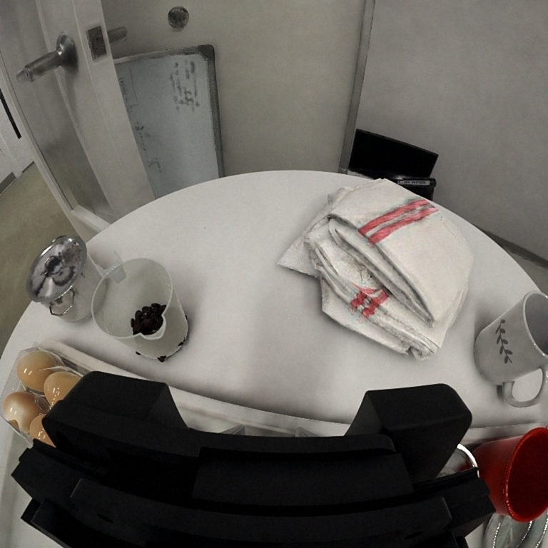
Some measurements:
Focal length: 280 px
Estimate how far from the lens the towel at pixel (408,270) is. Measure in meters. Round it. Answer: Judging by eye, the towel at pixel (408,270) is 0.24 metres from the camera.
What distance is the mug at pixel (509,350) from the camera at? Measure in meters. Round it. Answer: Measured from the camera, the mug at pixel (509,350) is 0.21 metres away.
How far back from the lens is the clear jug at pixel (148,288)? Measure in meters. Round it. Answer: From the lens, the clear jug at pixel (148,288) is about 0.28 metres away.
